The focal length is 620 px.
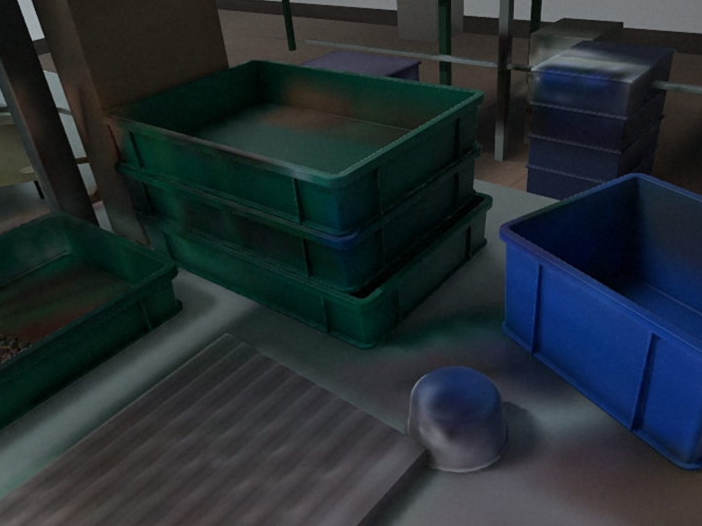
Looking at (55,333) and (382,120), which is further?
(382,120)

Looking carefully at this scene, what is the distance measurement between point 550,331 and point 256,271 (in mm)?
298

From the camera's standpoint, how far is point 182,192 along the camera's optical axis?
0.657 m

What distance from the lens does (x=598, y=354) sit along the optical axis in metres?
0.484

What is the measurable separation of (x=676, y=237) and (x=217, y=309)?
465 mm

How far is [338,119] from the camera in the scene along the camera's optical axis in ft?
2.556

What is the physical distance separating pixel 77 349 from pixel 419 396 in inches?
13.12

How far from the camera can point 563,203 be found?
1.849ft

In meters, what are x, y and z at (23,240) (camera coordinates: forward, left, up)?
(0.754, 0.393, 0.027)

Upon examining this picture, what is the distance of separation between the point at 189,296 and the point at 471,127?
0.359 metres

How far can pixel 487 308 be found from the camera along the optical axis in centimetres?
62.5

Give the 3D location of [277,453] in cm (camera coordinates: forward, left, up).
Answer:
(46.6, 5.5, -14.4)

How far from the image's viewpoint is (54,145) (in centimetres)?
75.1

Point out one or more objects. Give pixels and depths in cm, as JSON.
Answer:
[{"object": "green crate", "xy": [66, 359], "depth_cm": 58.3}, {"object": "upturned plastic tub", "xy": [474, 412], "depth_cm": 44.9}]

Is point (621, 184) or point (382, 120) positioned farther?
point (382, 120)

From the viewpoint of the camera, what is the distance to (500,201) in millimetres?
815

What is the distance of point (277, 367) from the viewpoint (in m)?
0.546
